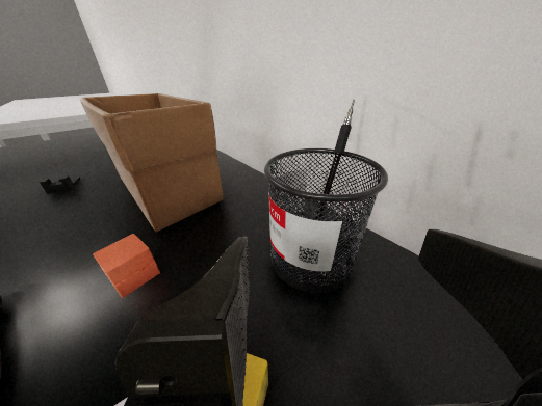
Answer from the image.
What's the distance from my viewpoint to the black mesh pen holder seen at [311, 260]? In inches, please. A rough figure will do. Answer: 6 inches
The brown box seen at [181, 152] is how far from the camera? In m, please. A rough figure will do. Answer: 0.23 metres
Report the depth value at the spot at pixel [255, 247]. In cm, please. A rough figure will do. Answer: 23 centimetres
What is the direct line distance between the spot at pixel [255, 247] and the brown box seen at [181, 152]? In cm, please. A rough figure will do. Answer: 13 centimetres
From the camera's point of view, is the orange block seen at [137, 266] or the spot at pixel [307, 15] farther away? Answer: The spot at pixel [307, 15]
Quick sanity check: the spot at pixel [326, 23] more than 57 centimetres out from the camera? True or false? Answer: False
